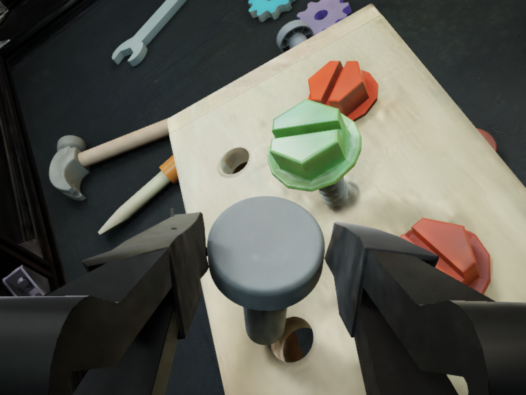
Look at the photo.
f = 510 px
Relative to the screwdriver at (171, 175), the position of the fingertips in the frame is lower.
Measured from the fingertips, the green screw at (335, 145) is 0.040 m away.
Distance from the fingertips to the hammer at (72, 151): 0.396 m.
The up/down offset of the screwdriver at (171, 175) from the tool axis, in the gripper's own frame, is 0.087 m down.
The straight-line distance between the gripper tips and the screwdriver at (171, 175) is 0.297 m.
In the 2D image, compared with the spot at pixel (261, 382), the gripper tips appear higher.
